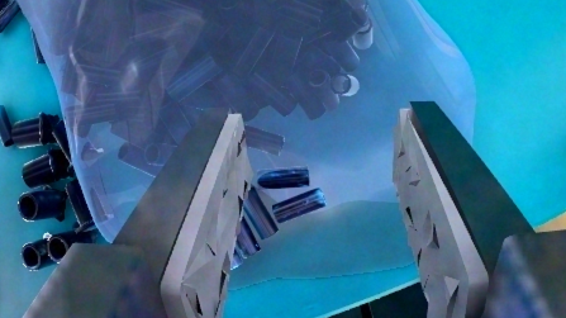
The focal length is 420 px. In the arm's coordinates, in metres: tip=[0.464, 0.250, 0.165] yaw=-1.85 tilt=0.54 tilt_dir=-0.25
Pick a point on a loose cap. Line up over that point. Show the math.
Loose cap: at (23, 134)
Going straight down, the gripper lands at: (327, 158)
Error right in the image ≈ -0.210 m
Error up in the image ≈ 0.023 m
Image right, in the arm's axes = (cos(yaw), sin(yaw)) = (cos(-1.85), sin(-1.85)) = (-0.276, -0.961)
Image up, in the arm's axes = (-sin(yaw), cos(yaw)) = (0.961, -0.276)
Move = error right × image right + error up × image up = -0.210 × (-0.276, -0.961) + 0.023 × (0.961, -0.276) = (0.080, 0.195) m
Goal = tip + move = (0.464, 0.250) + (0.080, 0.195) = (0.544, 0.445) m
Length of the move = √(0.080² + 0.195²) = 0.211 m
Lined up already (within 0.02 m)? 0.211 ≥ 0.02, so no
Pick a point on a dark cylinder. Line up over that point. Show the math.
Dark cylinder: at (315, 203)
Going straight down, the gripper lands at: (327, 158)
Error right in the image ≈ -0.007 m
Error up in the image ≈ -0.026 m
Image right, in the arm's axes = (cos(yaw), sin(yaw)) = (cos(-1.85), sin(-1.85)) = (-0.276, -0.961)
Image up, in the arm's axes = (-sin(yaw), cos(yaw)) = (0.961, -0.276)
Move = error right × image right + error up × image up = -0.007 × (-0.276, -0.961) + (-0.026) × (0.961, -0.276) = (-0.023, 0.014) m
Goal = tip + move = (0.464, 0.250) + (-0.023, 0.014) = (0.441, 0.264) m
Length of the move = √((-0.023)² + 0.014²) = 0.027 m
Lined up already (within 0.02 m)? 0.027 ≥ 0.02, so no
